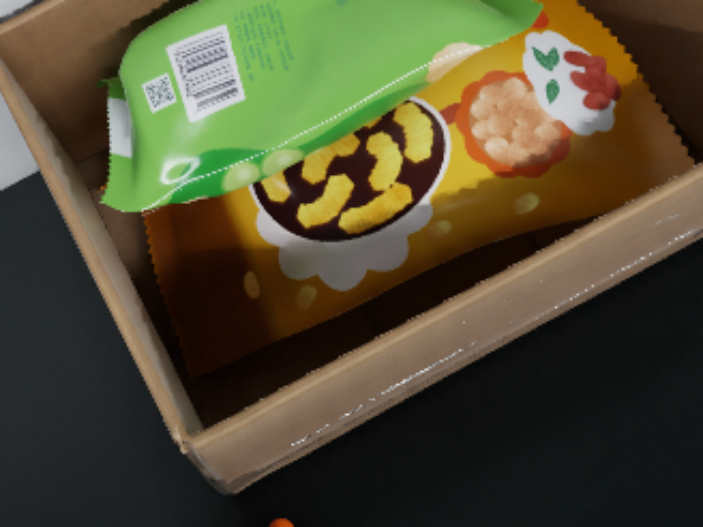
From the lens, the green snack bag at 273,63 is about 495 mm away.
The spot at 46,418 appears at a camera distance of 567 mm.
Along the camera's viewing axis, the spot at 146,37 is 488 mm out.
From the lens, the spot at 249,213 is about 535 mm away.
